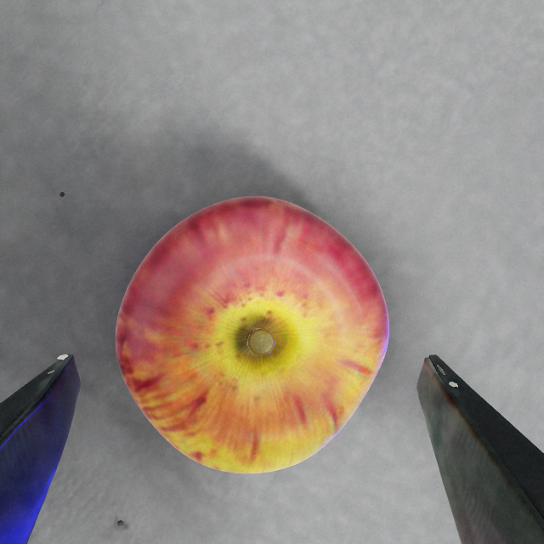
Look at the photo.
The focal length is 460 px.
Q: Tell me the distance from the viewpoint to the red apple near (238, 327). [cm] Round it. Number only.
A: 11
Q: how far is it the point at (363, 161) to the point at (5, 520)
[cm] Round it. Number only.
A: 14
Q: distance camera the point at (5, 520)
[cm] Round it. Number only.
A: 9
Q: What's the camera depth reading for the point at (486, 368)? [cm] Round it. Number only.
A: 17
Q: How much is the distance from the red apple near (238, 327) to the point at (429, 87)? [cm] Round it. Number only.
A: 12
Q: How far does the camera sit from the point at (429, 87)? [cm] Round it. Number only.
A: 16
Q: How far back from the lens is the point at (465, 275)? [cm] Round it. Number only.
A: 16
Q: How far away from the viewer does the point at (363, 161) sit? [cm] Round it. Number only.
A: 16
